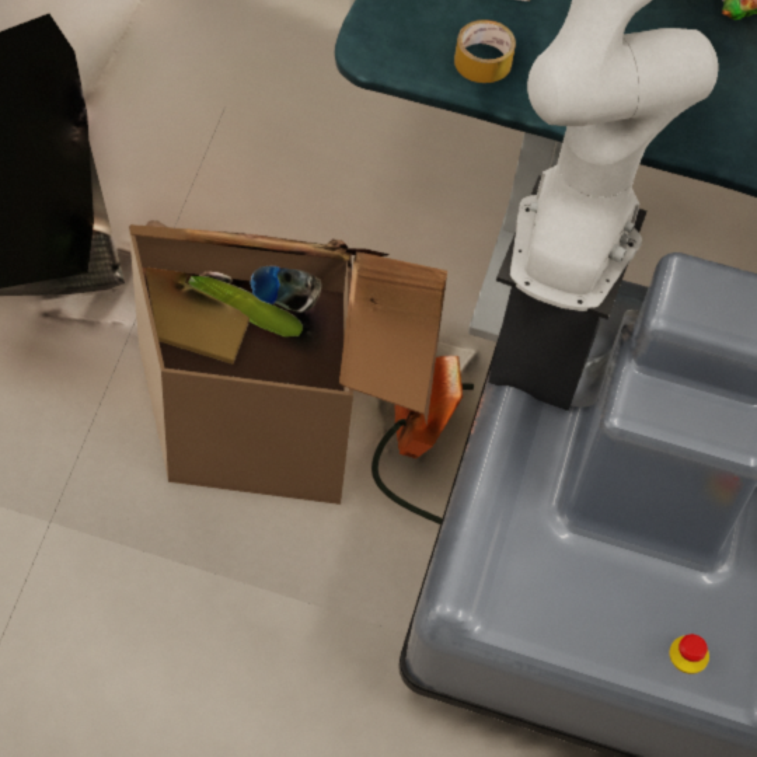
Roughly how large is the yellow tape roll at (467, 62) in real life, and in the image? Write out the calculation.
Real span ≈ 10.2 cm
Edges: (478, 82), (490, 21)
Span in pixels = sqrt((490 - 478)^2 + (82 - 21)^2) = 62 px
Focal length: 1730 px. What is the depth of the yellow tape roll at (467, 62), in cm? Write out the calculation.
Distance = focal length * real span / span in pixels = 1730 * 10.2 / 62 = 284.6 cm
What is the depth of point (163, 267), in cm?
305.5
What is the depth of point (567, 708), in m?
2.688
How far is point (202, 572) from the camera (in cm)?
304.9
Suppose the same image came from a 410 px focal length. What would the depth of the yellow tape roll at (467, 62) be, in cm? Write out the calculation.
Distance = focal length * real span / span in pixels = 410 * 10.2 / 62 = 67.5 cm
